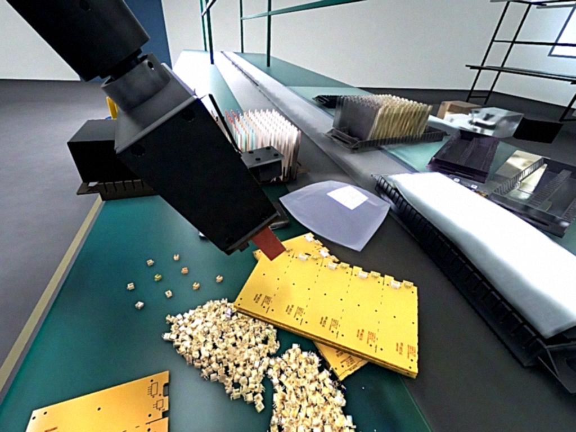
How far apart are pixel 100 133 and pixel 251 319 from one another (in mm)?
465

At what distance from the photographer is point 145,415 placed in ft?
0.77

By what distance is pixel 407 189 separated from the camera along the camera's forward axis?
22.42 inches

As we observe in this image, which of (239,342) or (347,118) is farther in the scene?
(347,118)

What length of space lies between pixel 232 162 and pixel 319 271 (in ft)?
0.80

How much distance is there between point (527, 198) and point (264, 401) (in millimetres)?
709

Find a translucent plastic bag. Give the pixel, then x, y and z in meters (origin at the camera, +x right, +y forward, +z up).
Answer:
[360, 215], at (0.136, 0.495, 0.002)

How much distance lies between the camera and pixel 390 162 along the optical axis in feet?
2.52

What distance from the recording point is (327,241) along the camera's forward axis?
1.534 feet

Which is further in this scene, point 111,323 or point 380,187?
point 380,187

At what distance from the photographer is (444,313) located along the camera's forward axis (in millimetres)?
357

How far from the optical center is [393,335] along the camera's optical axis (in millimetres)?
285

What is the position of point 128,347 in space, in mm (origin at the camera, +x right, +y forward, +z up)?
(-173, 287, -143)

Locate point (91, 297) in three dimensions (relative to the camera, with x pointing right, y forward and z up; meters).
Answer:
(-0.249, 0.335, -0.104)

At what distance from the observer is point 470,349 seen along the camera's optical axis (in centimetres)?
31.7

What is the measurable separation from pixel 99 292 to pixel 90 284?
2.2 cm

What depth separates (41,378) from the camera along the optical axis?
0.26 metres
